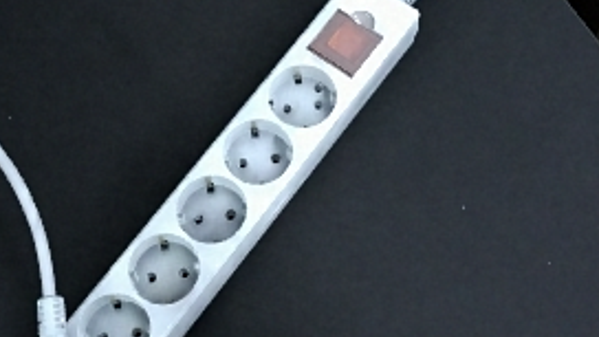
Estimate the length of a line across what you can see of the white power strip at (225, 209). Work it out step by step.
Physical size ~ 5.4 cm
Edges: (185, 177), (259, 236)
Apparent size = sqrt((259 - 185)**2 + (236 - 177)**2) = 95 px
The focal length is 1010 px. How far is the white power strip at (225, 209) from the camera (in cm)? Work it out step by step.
Depth = focal length * physical size / apparent size = 1010 * 5.4 / 95 = 57.4 cm
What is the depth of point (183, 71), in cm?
63.7
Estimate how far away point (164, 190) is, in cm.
60.9
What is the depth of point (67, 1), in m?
0.665
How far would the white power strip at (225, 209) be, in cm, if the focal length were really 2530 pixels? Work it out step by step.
Depth = focal length * physical size / apparent size = 2530 * 5.4 / 95 = 143.8 cm
